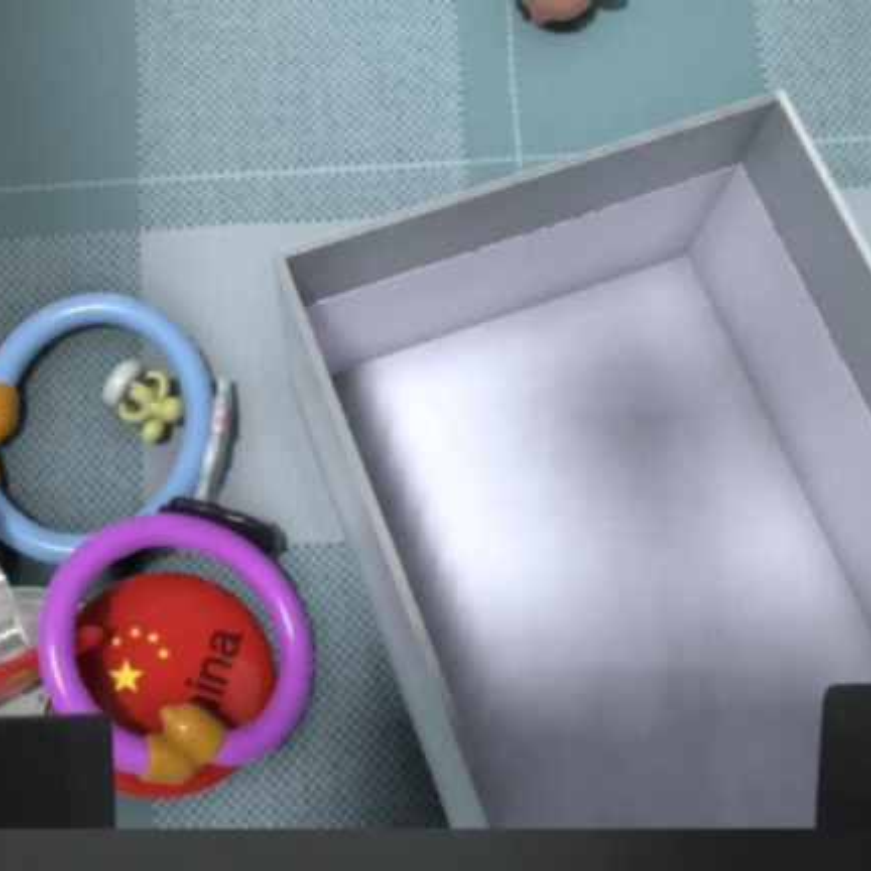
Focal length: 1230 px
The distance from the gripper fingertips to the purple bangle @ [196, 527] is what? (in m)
It's 0.144 m.
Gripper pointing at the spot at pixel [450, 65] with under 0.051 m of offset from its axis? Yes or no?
no
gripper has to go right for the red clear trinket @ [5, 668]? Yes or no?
no
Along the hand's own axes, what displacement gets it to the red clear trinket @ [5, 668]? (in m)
Move the gripper 0.075 m left, 0.032 m down and 0.116 m forward.
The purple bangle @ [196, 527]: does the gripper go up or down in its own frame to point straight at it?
In the gripper's frame, pointing straight at the purple bangle @ [196, 527] requires the gripper to move down.
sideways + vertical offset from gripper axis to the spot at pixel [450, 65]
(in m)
To center the spot at pixel [450, 65] on the tool axis, the gripper moves 0.013 m right and 0.088 m up.
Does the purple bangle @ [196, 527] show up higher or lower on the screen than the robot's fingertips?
The purple bangle @ [196, 527] is higher in the camera image.
